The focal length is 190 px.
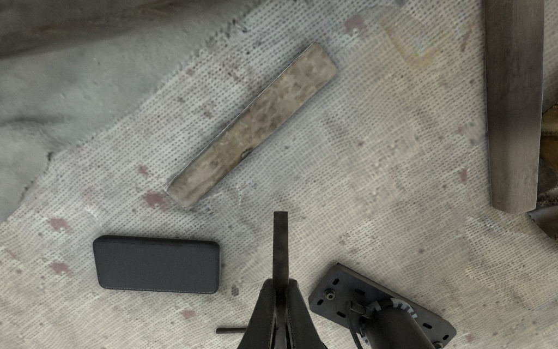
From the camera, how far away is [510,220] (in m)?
0.24

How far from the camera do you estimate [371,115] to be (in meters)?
0.21

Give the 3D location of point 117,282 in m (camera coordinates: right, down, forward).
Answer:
(-0.201, 0.134, 0.237)

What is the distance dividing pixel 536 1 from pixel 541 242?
27.8 centimetres

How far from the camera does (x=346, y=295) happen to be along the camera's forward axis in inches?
9.32

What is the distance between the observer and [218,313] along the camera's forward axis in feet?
0.87

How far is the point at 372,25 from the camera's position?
0.19m

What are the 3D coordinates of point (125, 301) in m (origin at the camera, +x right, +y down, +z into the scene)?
(-0.208, 0.171, 0.257)

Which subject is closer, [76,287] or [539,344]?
[76,287]

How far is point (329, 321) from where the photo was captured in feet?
0.89

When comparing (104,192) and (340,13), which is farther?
(104,192)

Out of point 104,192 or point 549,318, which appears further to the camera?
point 549,318

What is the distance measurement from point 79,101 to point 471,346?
606mm

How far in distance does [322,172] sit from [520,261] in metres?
0.30

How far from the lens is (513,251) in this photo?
249mm

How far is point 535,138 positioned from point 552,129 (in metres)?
0.04

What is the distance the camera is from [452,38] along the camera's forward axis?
0.19 meters
